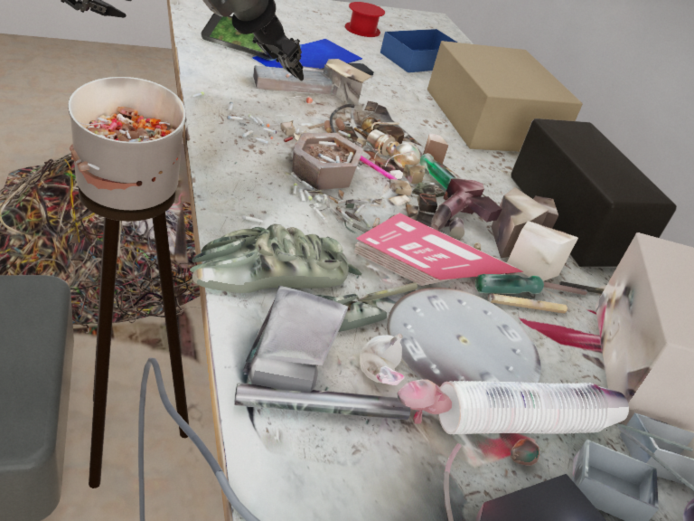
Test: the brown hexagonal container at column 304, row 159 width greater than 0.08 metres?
Yes.

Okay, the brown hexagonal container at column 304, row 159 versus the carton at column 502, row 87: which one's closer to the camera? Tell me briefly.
The closer one is the brown hexagonal container.

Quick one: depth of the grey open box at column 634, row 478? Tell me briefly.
That's 0.730 metres.

